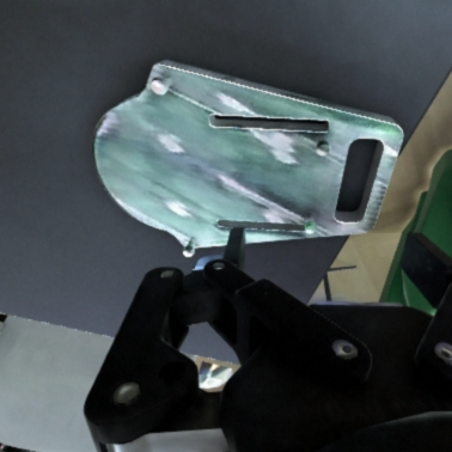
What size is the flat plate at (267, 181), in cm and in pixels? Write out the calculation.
Actual span ≈ 27.9 cm
Edges: (92, 136), (379, 210)
Span in the image = √((379 - 92)² + (210 - 136)²) = 296 px
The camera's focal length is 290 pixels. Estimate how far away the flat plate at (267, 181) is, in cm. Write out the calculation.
Depth = focal length · actual span / span in the image = 290 · 27.9 / 296 = 27.3 cm
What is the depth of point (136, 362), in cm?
7.1
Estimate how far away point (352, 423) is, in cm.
6.1
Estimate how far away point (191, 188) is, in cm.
28.9
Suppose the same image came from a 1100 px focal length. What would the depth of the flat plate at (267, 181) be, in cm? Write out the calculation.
Depth = focal length · actual span / span in the image = 1100 · 27.9 / 296 = 103.7 cm
